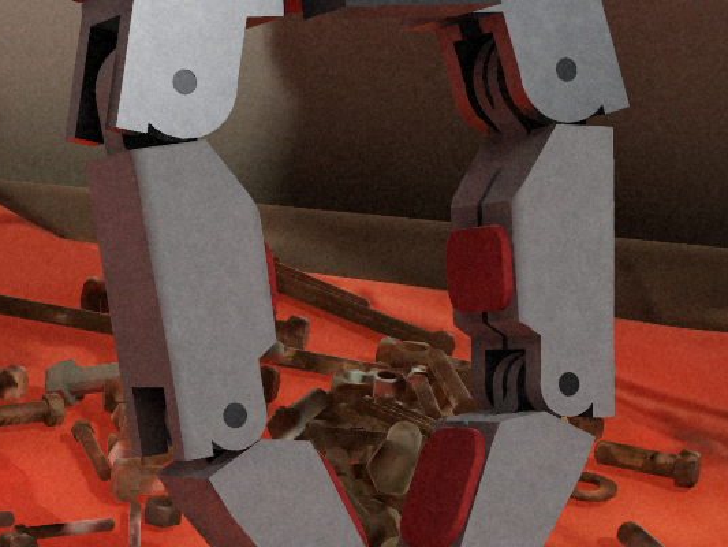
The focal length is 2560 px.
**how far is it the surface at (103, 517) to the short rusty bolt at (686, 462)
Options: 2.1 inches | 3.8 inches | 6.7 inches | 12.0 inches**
6.7 inches

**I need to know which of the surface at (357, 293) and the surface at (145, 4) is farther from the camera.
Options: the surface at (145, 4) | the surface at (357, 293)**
the surface at (357, 293)

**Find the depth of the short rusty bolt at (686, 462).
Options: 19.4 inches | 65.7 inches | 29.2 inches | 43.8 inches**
29.2 inches

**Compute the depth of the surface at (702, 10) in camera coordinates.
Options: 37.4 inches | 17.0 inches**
37.4 inches

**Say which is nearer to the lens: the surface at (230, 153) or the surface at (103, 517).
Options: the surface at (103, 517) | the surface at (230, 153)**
the surface at (103, 517)

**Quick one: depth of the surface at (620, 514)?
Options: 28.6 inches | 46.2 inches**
28.6 inches

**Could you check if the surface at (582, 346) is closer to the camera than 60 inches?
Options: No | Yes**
Yes

